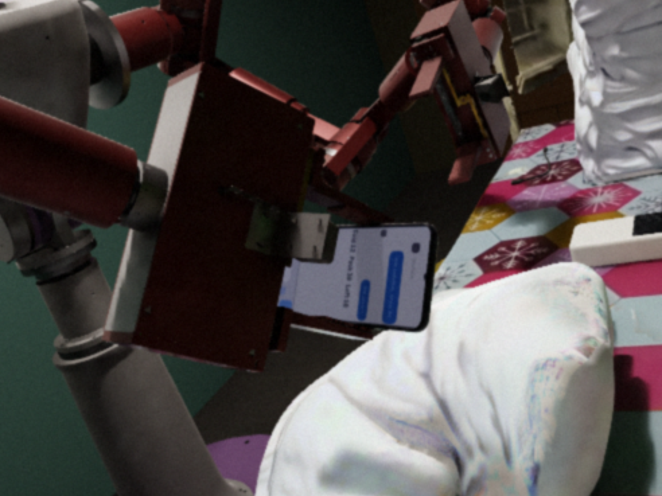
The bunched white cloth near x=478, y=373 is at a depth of 49.8 centimetres.
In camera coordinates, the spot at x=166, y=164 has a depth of 40.3 centimetres.
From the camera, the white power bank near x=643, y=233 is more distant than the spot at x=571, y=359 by 31.3 centimetres.
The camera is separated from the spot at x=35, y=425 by 189.2 centimetres.
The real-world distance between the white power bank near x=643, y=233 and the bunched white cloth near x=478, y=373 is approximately 39.4 centimetres.
